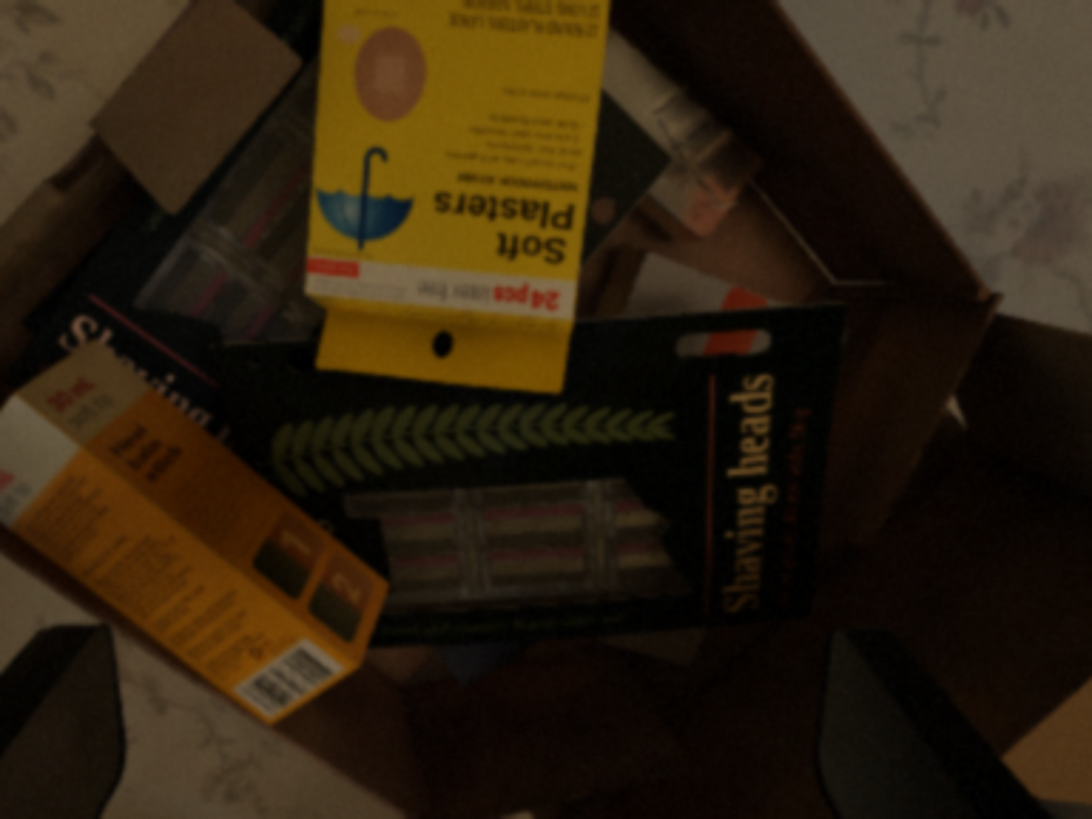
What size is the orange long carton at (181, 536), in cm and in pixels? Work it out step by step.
True span: about 13.3 cm
Endpoints: (8, 401), (354, 671)
Span in pixels = sqrt((354 - 8)^2 + (671 - 401)^2) = 439 px
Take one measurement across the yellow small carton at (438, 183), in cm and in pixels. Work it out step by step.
True span: about 7.9 cm
Endpoints: (313, 172), (588, 197)
Span in pixels = sqrt((588 - 313)^2 + (197 - 172)^2) = 276 px
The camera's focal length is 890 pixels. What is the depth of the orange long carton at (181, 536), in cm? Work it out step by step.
Distance from the camera = focal length * true span / span in pixels = 890 * 13.3 / 439 = 27.0 cm
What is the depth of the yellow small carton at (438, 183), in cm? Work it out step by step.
Distance from the camera = focal length * true span / span in pixels = 890 * 7.9 / 276 = 25.5 cm
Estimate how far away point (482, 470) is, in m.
0.304
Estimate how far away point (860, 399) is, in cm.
35.8
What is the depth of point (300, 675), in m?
0.293
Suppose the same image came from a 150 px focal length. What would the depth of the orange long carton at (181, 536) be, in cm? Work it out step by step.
Distance from the camera = focal length * true span / span in pixels = 150 * 13.3 / 439 = 4.5 cm
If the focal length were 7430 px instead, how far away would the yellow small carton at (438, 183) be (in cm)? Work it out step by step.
Distance from the camera = focal length * true span / span in pixels = 7430 * 7.9 / 276 = 212.7 cm
